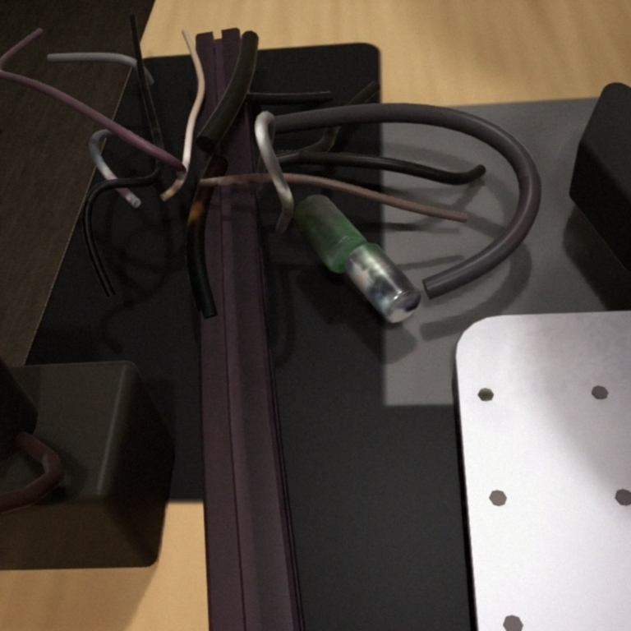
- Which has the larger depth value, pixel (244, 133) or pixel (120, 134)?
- pixel (244, 133)
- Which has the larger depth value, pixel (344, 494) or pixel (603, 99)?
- pixel (603, 99)
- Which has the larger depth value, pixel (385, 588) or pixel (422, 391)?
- pixel (422, 391)
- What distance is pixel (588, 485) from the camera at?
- 0.241 m
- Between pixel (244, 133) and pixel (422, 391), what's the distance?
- 0.159 m
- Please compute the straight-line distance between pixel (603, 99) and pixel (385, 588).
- 0.218 m
